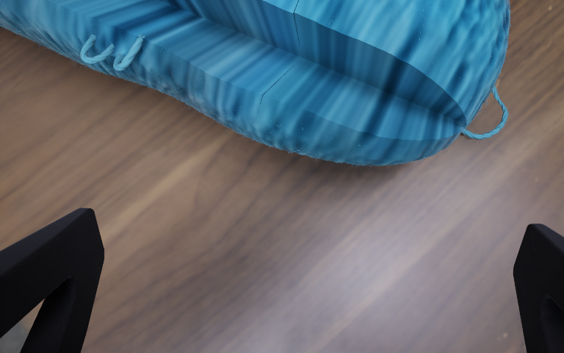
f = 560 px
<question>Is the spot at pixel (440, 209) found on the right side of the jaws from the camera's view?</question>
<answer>yep</answer>
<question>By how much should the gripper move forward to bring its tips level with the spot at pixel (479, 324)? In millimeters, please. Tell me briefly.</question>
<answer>It's 85 millimeters.</answer>
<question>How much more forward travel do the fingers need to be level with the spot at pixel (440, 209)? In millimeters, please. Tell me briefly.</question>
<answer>The spot at pixel (440, 209): 125 millimeters.</answer>
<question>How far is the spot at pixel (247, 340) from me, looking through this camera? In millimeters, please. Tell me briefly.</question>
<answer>Close to 264 millimeters.</answer>
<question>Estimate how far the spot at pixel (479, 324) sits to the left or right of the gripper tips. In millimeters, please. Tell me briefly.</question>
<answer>That's 82 millimeters to the right.</answer>
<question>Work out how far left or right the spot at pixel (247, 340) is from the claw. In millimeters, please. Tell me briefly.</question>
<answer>26 millimeters to the left, roughly.</answer>
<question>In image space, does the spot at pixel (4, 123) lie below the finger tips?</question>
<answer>Nope.</answer>
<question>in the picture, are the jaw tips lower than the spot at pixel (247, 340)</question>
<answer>Nope.</answer>
